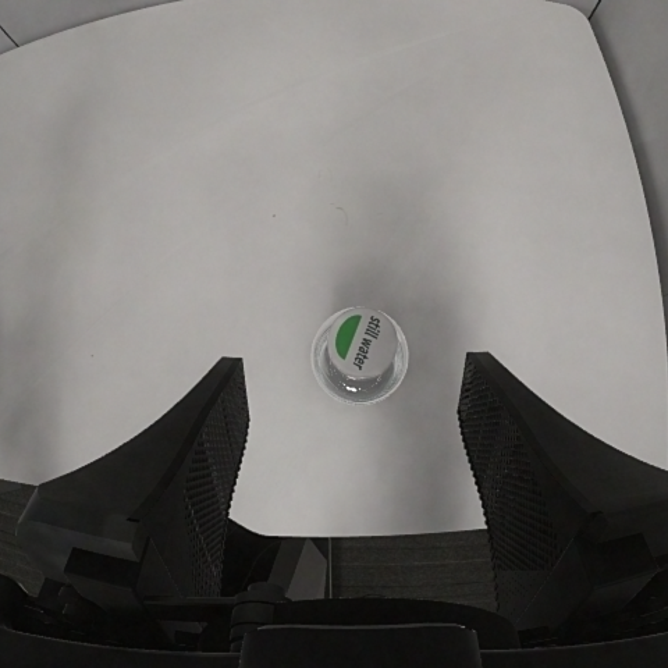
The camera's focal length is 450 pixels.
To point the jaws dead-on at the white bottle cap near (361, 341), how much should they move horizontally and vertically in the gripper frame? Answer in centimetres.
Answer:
Aligning the claw with the white bottle cap near (361, 341) in gripper coordinates takes 0.4 centimetres right and 2.5 centimetres down.
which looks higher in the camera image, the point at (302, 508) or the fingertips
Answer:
The fingertips are higher in the camera image.
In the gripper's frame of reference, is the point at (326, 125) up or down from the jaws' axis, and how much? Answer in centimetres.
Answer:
The up/down move of the end effector in its own frame that lines it up with the point at (326, 125) is 4.9 centimetres up.
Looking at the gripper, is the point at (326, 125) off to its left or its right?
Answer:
left
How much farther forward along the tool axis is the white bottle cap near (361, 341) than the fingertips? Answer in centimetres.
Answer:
6.6 centimetres.
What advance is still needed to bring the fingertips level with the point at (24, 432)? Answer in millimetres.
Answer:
168 millimetres more.
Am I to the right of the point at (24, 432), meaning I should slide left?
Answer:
Yes.
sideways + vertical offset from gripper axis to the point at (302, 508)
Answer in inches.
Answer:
The sideways and vertical offset from the gripper's axis to the point at (302, 508) is 1.6 inches left and 9.1 inches down.
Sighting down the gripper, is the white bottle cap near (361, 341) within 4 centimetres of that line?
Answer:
Yes.
